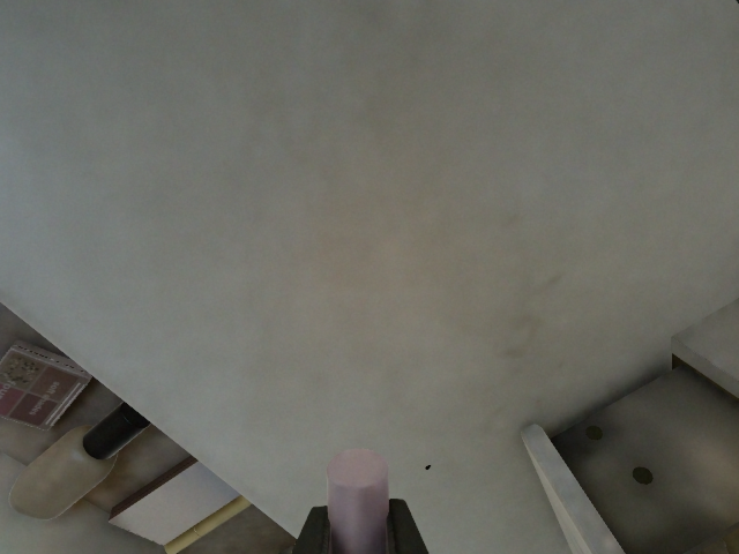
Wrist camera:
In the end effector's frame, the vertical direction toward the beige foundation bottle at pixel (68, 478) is down.
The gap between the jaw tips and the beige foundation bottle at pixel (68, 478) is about 30.5 cm.
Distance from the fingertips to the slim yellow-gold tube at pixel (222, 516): 37.4 cm.
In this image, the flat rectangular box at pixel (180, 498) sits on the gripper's left.
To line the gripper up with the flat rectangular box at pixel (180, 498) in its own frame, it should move 16.3 cm to the left and 23.8 cm down.
